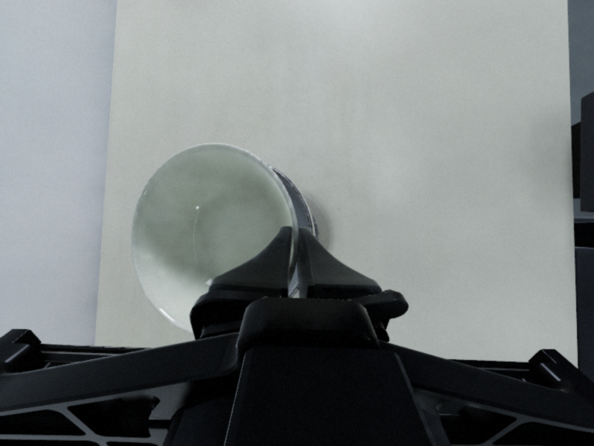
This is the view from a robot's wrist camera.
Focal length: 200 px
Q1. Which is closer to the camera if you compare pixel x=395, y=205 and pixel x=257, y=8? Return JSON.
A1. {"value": "pixel x=395, y=205"}

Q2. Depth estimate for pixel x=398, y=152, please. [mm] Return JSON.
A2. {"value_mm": 263}

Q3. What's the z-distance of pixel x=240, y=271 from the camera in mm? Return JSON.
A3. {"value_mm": 67}

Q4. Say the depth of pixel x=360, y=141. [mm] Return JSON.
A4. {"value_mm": 275}

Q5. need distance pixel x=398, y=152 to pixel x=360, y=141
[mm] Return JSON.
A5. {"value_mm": 52}

